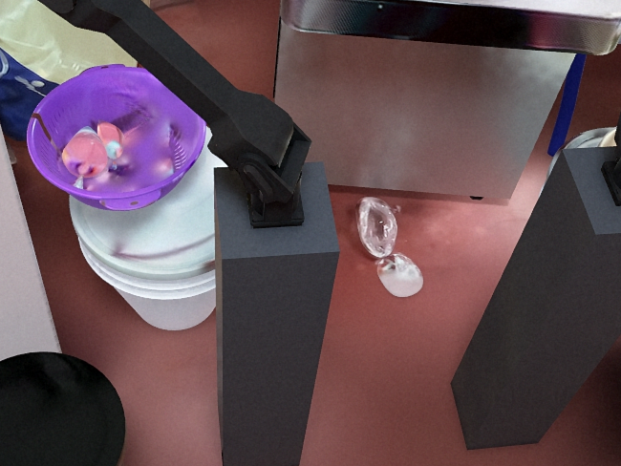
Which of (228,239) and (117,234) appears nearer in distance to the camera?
(228,239)

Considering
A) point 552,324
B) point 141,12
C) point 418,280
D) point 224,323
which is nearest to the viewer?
point 141,12

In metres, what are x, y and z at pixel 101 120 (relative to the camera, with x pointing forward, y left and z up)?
(1.420, 0.342, 0.184)

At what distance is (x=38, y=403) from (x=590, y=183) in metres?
0.822

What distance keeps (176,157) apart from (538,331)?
63.5 centimetres

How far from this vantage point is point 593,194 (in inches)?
43.85

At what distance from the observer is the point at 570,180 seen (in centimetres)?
113.5

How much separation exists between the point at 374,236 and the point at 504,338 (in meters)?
0.550

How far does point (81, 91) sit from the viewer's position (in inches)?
55.54

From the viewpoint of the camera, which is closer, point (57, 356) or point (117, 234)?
point (57, 356)

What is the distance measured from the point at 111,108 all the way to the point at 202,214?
0.240 m

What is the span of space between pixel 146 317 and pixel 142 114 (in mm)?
430

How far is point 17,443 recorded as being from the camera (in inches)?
47.35

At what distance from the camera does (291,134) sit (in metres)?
0.980

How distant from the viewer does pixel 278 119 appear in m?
0.957

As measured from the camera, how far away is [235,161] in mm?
954

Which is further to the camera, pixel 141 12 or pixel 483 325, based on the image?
pixel 483 325

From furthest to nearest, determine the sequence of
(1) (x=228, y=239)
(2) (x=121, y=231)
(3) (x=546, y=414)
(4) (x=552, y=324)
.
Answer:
1. (3) (x=546, y=414)
2. (2) (x=121, y=231)
3. (4) (x=552, y=324)
4. (1) (x=228, y=239)

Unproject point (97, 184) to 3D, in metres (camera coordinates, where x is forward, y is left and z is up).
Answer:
(1.394, 0.343, 0.078)

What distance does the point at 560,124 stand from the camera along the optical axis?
204.0 centimetres

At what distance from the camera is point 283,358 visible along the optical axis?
1233 millimetres

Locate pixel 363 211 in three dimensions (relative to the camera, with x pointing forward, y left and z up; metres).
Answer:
(1.943, -0.118, 0.048)

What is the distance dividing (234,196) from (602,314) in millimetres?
570
